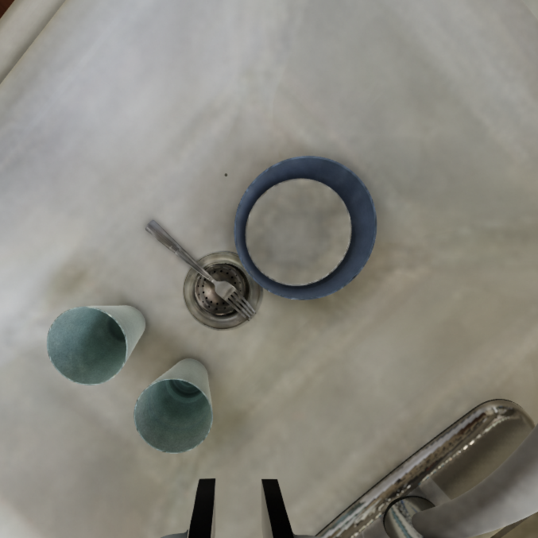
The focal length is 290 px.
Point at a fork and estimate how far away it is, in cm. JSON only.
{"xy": [162, 236], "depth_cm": 42.2}
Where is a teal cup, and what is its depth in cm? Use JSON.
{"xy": [77, 334], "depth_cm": 37.1}
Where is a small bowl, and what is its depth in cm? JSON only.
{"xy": [286, 242], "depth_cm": 41.5}
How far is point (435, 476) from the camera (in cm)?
24.0
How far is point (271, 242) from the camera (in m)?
0.416
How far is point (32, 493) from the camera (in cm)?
30.3
